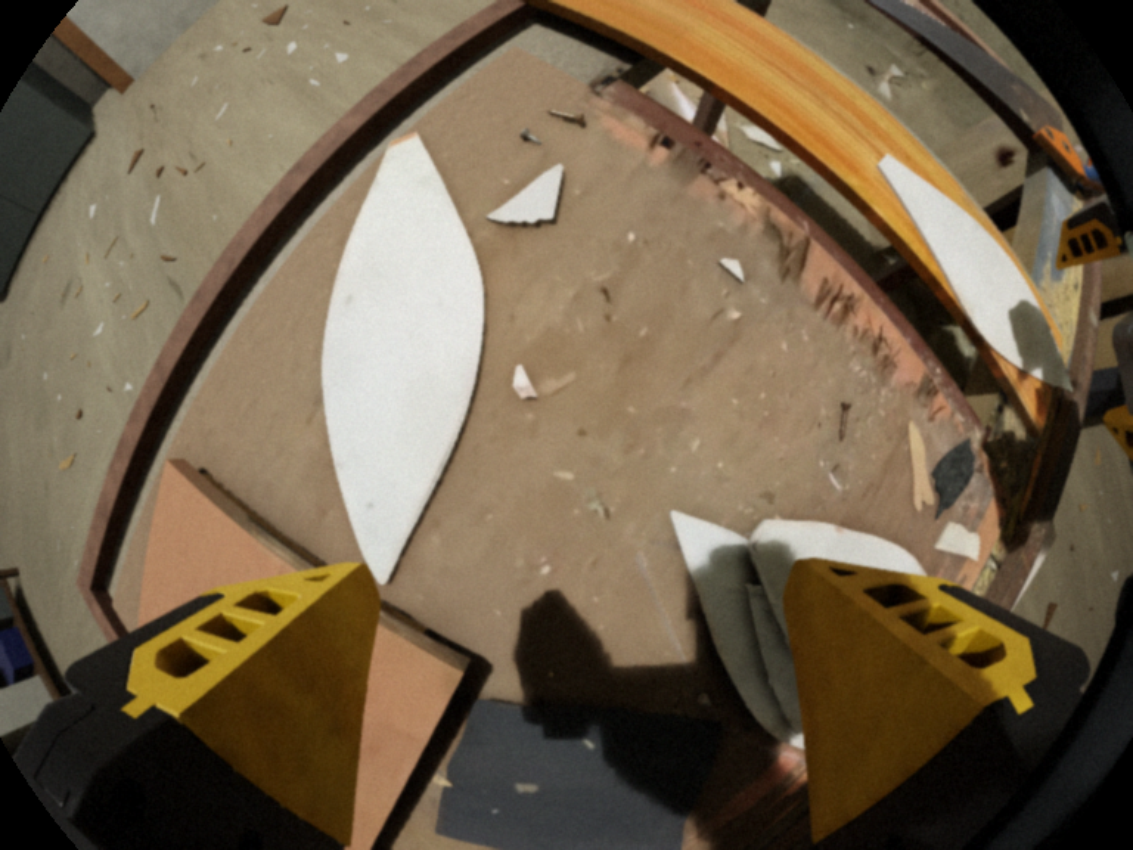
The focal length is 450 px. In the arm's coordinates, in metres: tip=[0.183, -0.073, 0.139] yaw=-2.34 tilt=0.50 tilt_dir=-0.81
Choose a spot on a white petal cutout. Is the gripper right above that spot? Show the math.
White petal cutout: pixel (403, 254)
Where the gripper would land: (576, 514)
Error right in the image ~ -0.086 m
Error up in the image ~ 0.129 m
Image right, in the arm's axes = (cos(yaw), sin(yaw)) = (cos(-2.34), sin(-2.34)) = (-0.696, -0.718)
Image up, in the arm's axes = (-sin(yaw), cos(yaw)) = (0.718, -0.696)
Move = error right * image right + error up * image up = -0.086 * (-0.696, -0.718) + 0.129 * (0.718, -0.696) = (0.152, -0.028) m
Goal = tip + move = (0.183, -0.073) + (0.152, -0.028) = (0.335, -0.101) m
Length of the move = sqrt(0.152**2 + (-0.028)**2) = 0.155 m
Lined up (within 0.02 m)? 0.155 >= 0.02, so no
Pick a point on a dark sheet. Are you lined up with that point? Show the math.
Dark sheet: pixel (601, 790)
Where the gripper would land: (576, 514)
Error right in the image ~ 0.013 m
Error up in the image ~ -0.160 m
Image right, in the arm's axes = (cos(yaw), sin(yaw)) = (cos(-2.34), sin(-2.34)) = (-0.696, -0.718)
Image up, in the arm's axes = (-sin(yaw), cos(yaw)) = (0.718, -0.696)
Move = error right * image right + error up * image up = 0.013 * (-0.696, -0.718) + (-0.160) * (0.718, -0.696) = (-0.124, 0.102) m
Goal = tip + move = (0.183, -0.073) + (-0.124, 0.102) = (0.059, 0.029) m
Length of the move = sqrt((-0.124)**2 + 0.102**2) = 0.161 m
Lined up (within 0.02 m)? 0.161 >= 0.02, so no
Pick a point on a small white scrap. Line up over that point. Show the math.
Small white scrap: pixel (524, 208)
Where the gripper would land: (576, 514)
Error right in the image ~ -0.024 m
Error up in the image ~ 0.150 m
Image right, in the arm's axes = (cos(yaw), sin(yaw)) = (cos(-2.34), sin(-2.34)) = (-0.696, -0.718)
Image up, in the arm's axes = (-sin(yaw), cos(yaw)) = (0.718, -0.696)
Move = error right * image right + error up * image up = -0.024 * (-0.696, -0.718) + 0.150 * (0.718, -0.696) = (0.124, -0.087) m
Goal = tip + move = (0.183, -0.073) + (0.124, -0.087) = (0.307, -0.160) m
Length of the move = sqrt(0.124**2 + (-0.087)**2) = 0.151 m
Already lined up (within 0.02 m)? 0.151 >= 0.02, so no
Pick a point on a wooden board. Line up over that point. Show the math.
Wooden board: pixel (859, 124)
Where the gripper would land: (576, 514)
Error right in the image ~ 0.187 m
Error up in the image ~ 0.232 m
Image right, in the arm's axes = (cos(yaw), sin(yaw)) = (cos(-2.34), sin(-2.34)) = (-0.696, -0.718)
Image up, in the arm's axes = (-sin(yaw), cos(yaw)) = (0.718, -0.696)
Move = error right * image right + error up * image up = 0.187 * (-0.696, -0.718) + 0.232 * (0.718, -0.696) = (0.036, -0.296) m
Goal = tip + move = (0.183, -0.073) + (0.036, -0.296) = (0.219, -0.369) m
Length of the move = sqrt(0.036**2 + (-0.296)**2) = 0.298 m
Already lined up (within 0.02 m)? 0.298 >= 0.02, so no
